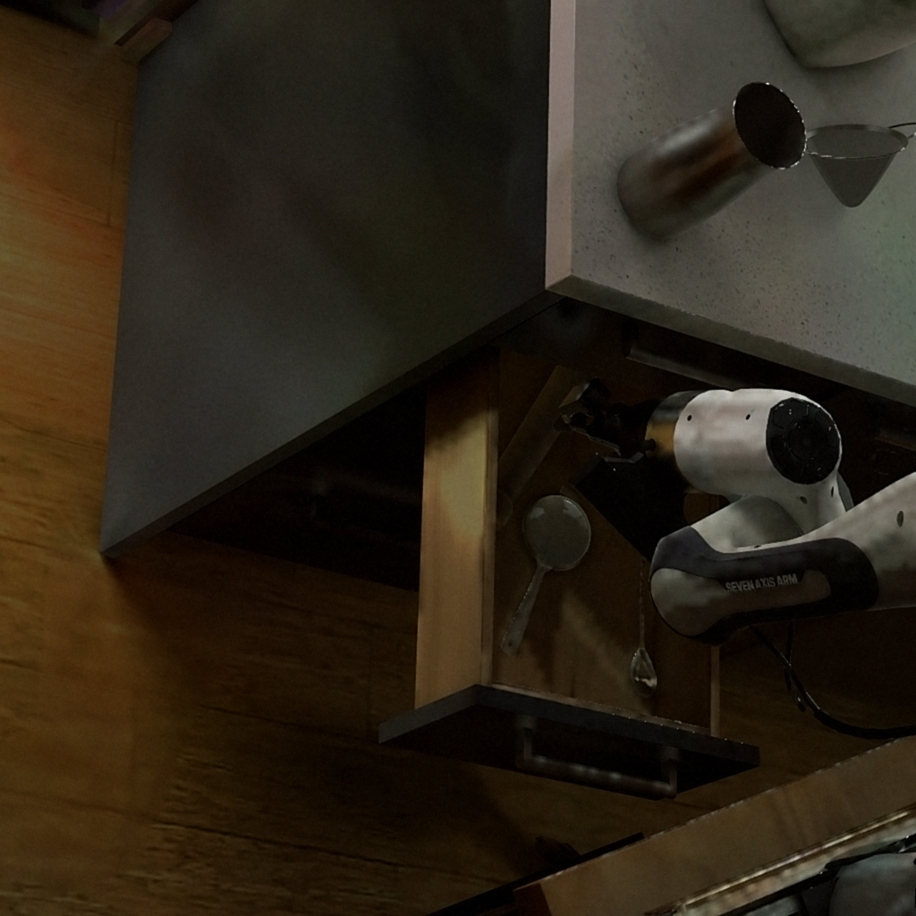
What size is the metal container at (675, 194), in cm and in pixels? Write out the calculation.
True size ≈ 17.3 cm
Edges: (625, 212), (797, 109)
Size in the image = sqrt((797 - 625)^2 + (212 - 109)^2) = 200 px
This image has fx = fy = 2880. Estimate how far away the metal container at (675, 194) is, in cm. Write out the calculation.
Distance = focal length * true size / size in the image = 2880 * 17.3 / 200 = 249.1 cm
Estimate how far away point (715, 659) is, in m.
2.670
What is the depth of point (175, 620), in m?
3.168
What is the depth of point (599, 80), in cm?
249.8
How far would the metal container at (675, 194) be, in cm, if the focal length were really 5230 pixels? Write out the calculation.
Distance = focal length * true size / size in the image = 5230 * 17.3 / 200 = 452.4 cm
